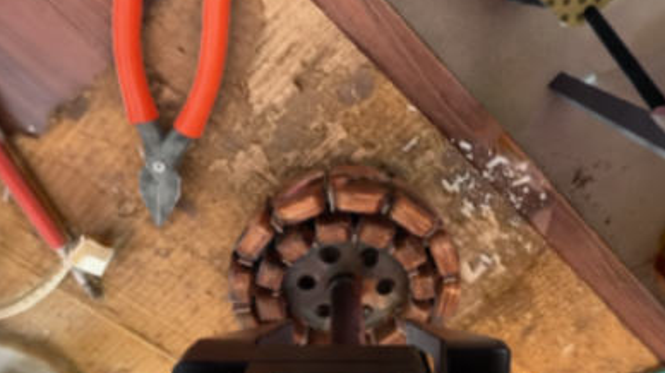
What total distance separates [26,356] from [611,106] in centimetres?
91.4

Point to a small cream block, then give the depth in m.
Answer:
(98, 248), 0.277 m

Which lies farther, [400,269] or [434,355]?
[400,269]

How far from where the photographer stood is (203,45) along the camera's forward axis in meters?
0.226

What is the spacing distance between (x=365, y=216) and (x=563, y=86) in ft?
3.036

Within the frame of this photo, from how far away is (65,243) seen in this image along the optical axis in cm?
28.5

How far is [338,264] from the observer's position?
24.3 cm

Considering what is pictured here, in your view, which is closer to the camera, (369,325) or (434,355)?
(434,355)

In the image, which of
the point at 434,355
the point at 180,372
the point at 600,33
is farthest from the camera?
the point at 600,33

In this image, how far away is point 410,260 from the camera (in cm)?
22.8

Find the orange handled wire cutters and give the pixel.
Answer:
(194,118)

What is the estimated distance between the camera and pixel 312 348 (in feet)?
0.420

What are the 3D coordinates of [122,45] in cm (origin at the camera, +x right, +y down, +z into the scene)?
(-10.5, -7.1, 22.4)

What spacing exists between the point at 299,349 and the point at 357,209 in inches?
3.91

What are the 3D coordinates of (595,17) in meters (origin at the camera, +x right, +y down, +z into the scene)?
(0.379, -0.243, 0.613)

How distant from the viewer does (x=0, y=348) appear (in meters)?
0.322

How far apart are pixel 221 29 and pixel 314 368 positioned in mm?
171

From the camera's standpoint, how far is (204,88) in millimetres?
233

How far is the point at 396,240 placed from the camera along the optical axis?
0.232 metres
